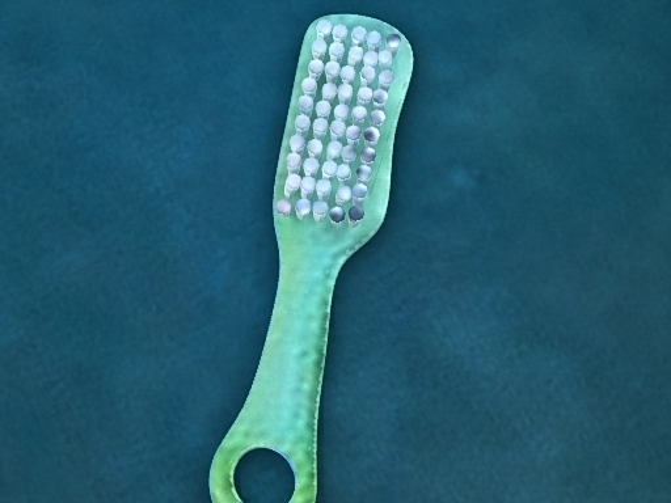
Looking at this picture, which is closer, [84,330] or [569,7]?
[84,330]

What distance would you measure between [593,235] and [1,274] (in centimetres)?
18.3

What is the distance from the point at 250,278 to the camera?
45.0 cm

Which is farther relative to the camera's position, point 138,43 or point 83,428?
point 138,43

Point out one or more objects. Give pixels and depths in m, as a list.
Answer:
- green brush (321, 127): 0.446 m

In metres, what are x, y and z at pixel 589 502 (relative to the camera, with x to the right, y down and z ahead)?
(0.075, 0.075, 0.436)

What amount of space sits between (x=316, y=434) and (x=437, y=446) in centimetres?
3.6

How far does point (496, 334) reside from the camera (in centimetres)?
44.8

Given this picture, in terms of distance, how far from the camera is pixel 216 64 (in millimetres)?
467

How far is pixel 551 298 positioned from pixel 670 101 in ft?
0.251

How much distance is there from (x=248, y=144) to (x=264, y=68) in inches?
1.02

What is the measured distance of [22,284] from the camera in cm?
44.7

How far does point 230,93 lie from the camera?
0.465 m

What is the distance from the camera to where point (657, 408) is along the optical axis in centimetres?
44.4

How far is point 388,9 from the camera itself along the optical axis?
1.555 ft

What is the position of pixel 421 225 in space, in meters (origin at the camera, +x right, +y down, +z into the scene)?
(0.027, -0.008, 0.456)

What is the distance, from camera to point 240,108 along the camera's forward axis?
1.522ft
